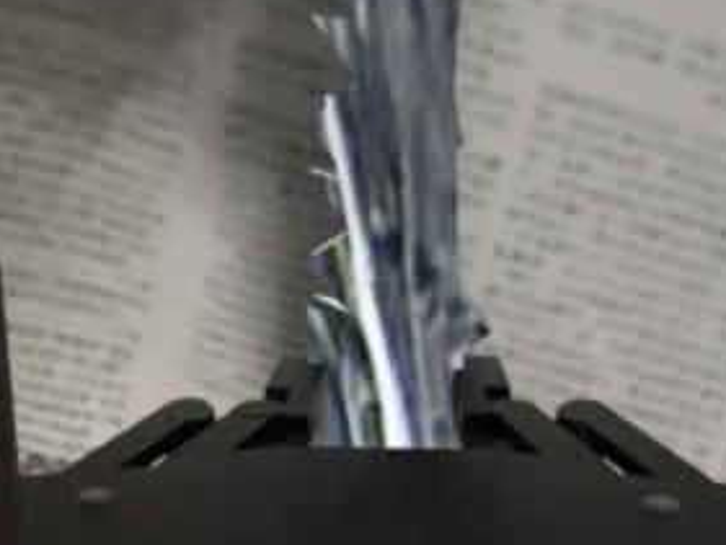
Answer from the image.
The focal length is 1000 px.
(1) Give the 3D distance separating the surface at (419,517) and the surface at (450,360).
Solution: 6.0 centimeters
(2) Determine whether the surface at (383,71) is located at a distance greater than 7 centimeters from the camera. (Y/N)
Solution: Y
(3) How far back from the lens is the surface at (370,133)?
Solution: 15.4 centimeters
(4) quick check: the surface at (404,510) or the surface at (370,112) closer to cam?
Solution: the surface at (404,510)
